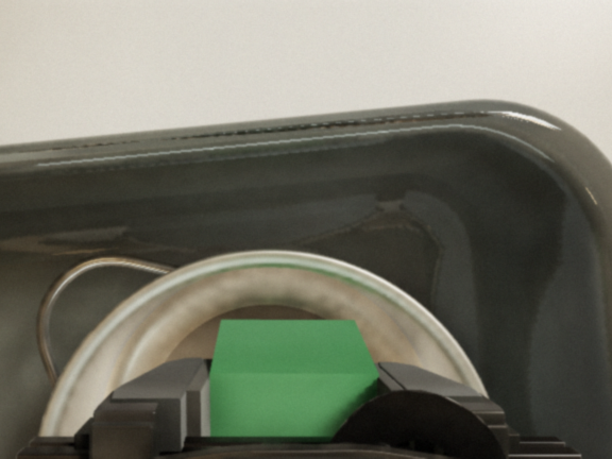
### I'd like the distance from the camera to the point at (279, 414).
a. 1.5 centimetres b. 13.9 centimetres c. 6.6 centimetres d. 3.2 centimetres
b. 13.9 centimetres

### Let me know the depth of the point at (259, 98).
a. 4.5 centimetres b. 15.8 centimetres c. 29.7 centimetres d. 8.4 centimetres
b. 15.8 centimetres

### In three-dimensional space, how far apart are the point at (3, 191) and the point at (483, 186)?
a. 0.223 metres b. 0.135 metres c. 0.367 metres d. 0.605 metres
b. 0.135 metres

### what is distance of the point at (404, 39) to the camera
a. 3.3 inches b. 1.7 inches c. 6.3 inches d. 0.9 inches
c. 6.3 inches

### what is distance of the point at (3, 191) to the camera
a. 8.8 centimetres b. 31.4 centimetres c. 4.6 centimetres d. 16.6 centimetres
d. 16.6 centimetres

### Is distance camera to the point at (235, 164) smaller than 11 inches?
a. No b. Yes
b. Yes

